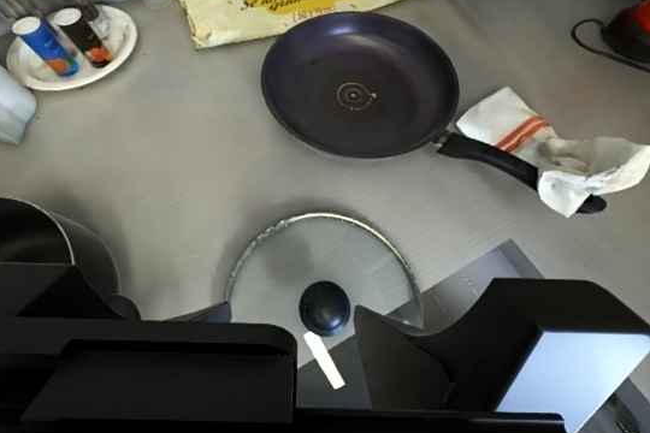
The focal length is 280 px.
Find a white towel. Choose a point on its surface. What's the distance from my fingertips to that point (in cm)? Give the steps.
Where the fingertips would meet: pixel (292, 311), depth ≈ 15.3 cm
White towel: pixel (488, 123), depth ≈ 45.5 cm
Ahead = object depth − fingertip depth = 45.5 − 15.3 = 30.2 cm
Right of the fingertips ≈ 30.1 cm
Down from the fingertips ≈ -16.1 cm
Total distance = √(ahead² + right² + down²) = √(30.2² + 30.1² + (-16.1)²) = 45.6 cm
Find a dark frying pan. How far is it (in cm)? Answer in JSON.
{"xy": [335, 90], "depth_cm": 50.3}
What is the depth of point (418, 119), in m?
0.476
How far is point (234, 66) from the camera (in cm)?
54.0
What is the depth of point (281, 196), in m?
0.426
